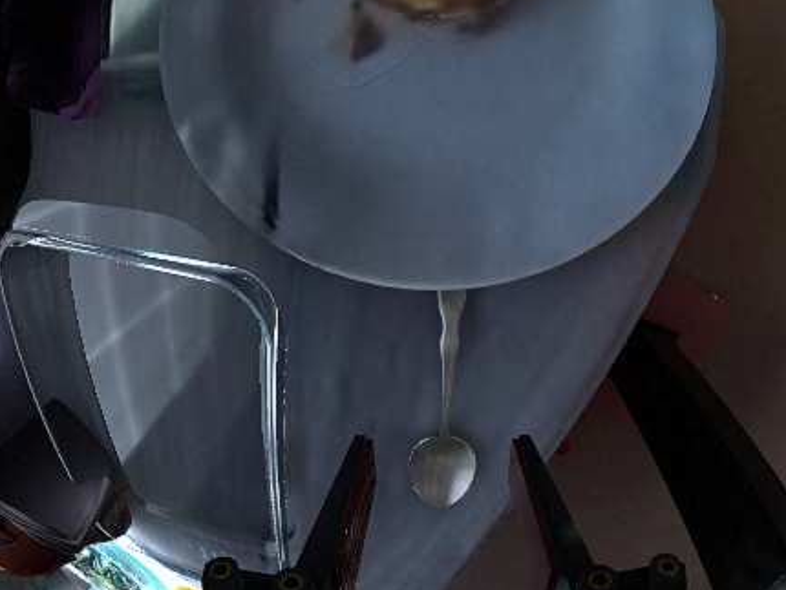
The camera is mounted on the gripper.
### Is 81 mm more than the distance from the fingertips to the plate at (320, 156)?
(A) Yes
(B) No
(B) No

### Work out how far left or right the clear glass baking dish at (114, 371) is from the claw.
(A) 216 mm to the right
(B) 216 mm to the left
(B) 216 mm to the left

### What depth does the camera see the clear glass baking dish at?
(A) 122 mm
(B) 39 mm
(C) 69 mm
(D) 214 mm
(D) 214 mm

### Is point (17, 448) inside 600 mm of the manipulator's finger tips?
(A) Yes
(B) No
(A) Yes

### Which is closest to the pincers, point (616, 75) or point (615, 139)?
(A) point (616, 75)
(B) point (615, 139)
(B) point (615, 139)

